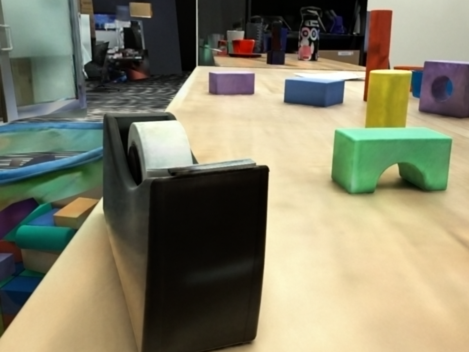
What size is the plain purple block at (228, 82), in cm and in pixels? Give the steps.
Physical size ≈ 8.3 cm
Edges: (208, 83), (254, 82)
Size in the image = √((254 - 208)² + (83 - 82)²) = 46 px
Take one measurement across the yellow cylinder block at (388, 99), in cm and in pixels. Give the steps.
Physical size ≈ 3.8 cm
Edges: (367, 97), (408, 101)
Size in the image = √((408 - 367)² + (101 - 97)²) = 41 px
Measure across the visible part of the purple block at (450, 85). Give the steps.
Physical size ≈ 7.9 cm
Edges: (447, 116), (454, 61)
Size in the image = √((454 - 447)² + (116 - 61)²) = 55 px
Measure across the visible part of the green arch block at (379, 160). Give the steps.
Physical size ≈ 8.3 cm
Edges: (332, 161), (449, 159)
Size in the image = √((449 - 332)² + (161 - 159)²) = 117 px
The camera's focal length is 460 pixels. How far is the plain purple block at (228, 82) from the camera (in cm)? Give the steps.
Distance from the camera = focal length × physical size / size in the image = 460 × 8.3 / 46 = 83.0 cm
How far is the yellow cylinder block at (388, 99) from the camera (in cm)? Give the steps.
Distance from the camera = focal length × physical size / size in the image = 460 × 3.8 / 41 = 42.6 cm
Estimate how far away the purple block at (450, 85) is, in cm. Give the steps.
Distance from the camera = focal length × physical size / size in the image = 460 × 7.9 / 55 = 66.1 cm
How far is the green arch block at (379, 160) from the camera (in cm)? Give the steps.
Distance from the camera = focal length × physical size / size in the image = 460 × 8.3 / 117 = 32.6 cm
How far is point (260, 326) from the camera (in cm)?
17.0
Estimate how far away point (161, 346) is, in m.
0.146
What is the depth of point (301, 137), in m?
0.502
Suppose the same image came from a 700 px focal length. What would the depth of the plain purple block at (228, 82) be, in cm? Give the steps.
Distance from the camera = focal length × physical size / size in the image = 700 × 8.3 / 46 = 126.3 cm
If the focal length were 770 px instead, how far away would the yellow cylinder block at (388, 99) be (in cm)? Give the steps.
Distance from the camera = focal length × physical size / size in the image = 770 × 3.8 / 41 = 71.4 cm
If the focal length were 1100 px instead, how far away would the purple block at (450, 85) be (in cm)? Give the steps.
Distance from the camera = focal length × physical size / size in the image = 1100 × 7.9 / 55 = 158.0 cm
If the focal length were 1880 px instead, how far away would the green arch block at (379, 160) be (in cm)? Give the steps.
Distance from the camera = focal length × physical size / size in the image = 1880 × 8.3 / 117 = 133.4 cm
